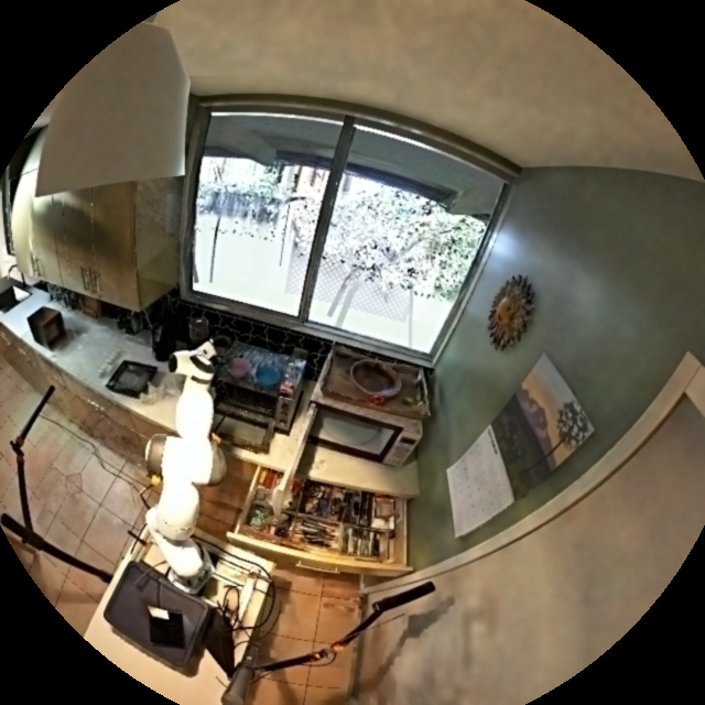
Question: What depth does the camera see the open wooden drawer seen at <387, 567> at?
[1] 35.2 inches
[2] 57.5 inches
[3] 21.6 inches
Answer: [1]

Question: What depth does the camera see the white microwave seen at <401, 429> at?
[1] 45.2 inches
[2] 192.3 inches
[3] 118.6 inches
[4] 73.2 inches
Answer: [1]

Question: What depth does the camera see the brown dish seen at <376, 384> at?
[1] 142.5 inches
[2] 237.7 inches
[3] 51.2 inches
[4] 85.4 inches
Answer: [3]

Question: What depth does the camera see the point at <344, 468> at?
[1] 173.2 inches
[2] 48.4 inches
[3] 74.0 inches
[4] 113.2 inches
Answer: [2]

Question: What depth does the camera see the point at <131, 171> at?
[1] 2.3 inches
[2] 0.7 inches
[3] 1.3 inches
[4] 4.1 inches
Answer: [4]

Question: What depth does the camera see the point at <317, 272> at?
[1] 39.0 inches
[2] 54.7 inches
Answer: [2]

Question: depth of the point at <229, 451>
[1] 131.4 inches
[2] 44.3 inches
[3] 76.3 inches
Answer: [2]

